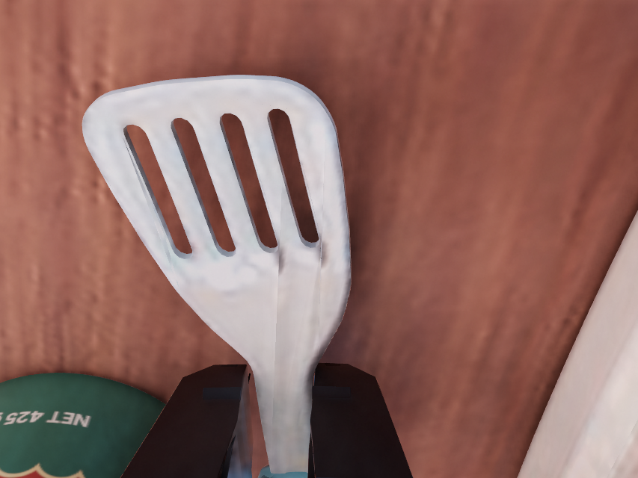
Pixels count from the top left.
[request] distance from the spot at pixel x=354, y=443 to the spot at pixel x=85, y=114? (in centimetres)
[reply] Approximately 7 cm
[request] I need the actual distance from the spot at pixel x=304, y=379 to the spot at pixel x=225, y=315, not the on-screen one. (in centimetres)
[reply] Approximately 2 cm
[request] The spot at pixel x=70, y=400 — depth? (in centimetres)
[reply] Approximately 18 cm
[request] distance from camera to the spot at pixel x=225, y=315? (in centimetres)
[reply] Approximately 14 cm
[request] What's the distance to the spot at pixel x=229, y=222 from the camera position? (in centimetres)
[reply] Approximately 13 cm
